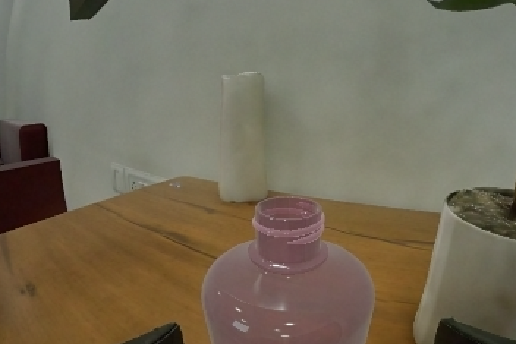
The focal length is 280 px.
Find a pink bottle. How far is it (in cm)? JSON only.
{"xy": [285, 308], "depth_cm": 7.1}
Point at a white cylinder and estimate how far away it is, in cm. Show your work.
Position in the image: (247, 188)
Edge pixels: (238, 74), (243, 203)
Apparent span = √((243 - 238)² + (203 - 74)²) = 129 px
Real span ≈ 20.4 cm
Depth = focal length × real span / apparent span = 280 × 20.4 / 129 = 44.3 cm
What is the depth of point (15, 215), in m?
0.789
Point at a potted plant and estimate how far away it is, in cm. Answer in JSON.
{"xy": [493, 256], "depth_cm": 10.6}
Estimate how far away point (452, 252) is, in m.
0.130
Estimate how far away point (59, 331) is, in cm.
12.5
